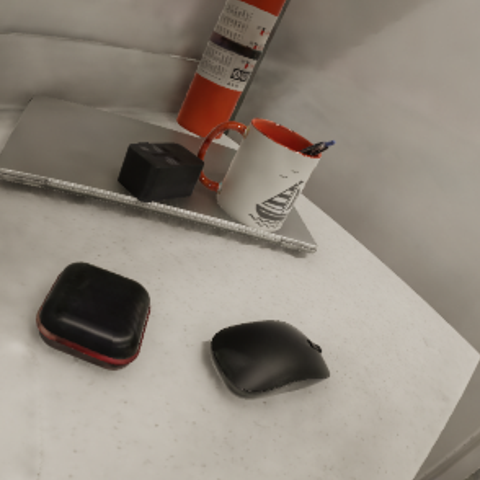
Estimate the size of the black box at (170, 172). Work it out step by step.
Real span ≈ 8.3 cm
Opposite edges: (119, 172), (200, 172)
Span in the image = 200 - 119 = 81 px
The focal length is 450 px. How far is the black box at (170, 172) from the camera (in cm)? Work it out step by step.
Distance from the camera = focal length * real span / span in the image = 450 * 8.3 / 81 = 46.1 cm
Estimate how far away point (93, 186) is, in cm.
40.9
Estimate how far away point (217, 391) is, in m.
0.31
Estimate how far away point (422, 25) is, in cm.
53.4
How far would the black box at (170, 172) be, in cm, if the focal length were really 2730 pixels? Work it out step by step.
Distance from the camera = focal length * real span / span in the image = 2730 * 8.3 / 81 = 279.7 cm
